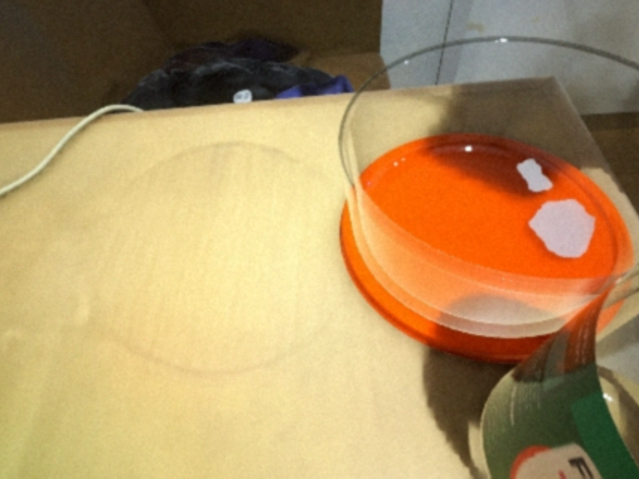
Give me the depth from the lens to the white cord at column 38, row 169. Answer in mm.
298 mm.
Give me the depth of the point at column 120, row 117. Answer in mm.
335 mm.
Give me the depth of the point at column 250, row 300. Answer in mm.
222 mm.
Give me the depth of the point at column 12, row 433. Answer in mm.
188 mm.
